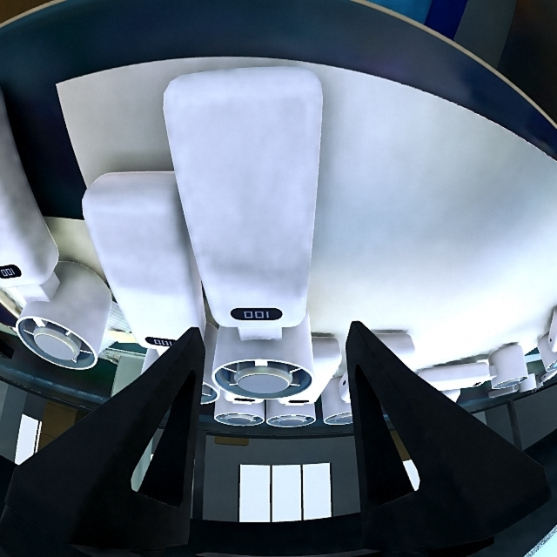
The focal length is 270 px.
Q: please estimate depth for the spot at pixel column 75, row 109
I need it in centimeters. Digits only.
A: 6.7
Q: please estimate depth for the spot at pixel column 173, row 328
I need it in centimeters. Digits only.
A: 12.4
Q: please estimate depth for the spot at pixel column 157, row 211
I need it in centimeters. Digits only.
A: 8.0
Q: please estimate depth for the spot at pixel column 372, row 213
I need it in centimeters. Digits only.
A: 11.3
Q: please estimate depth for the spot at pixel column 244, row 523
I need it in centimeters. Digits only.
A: 76.0
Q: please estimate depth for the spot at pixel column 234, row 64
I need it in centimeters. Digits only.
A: 6.4
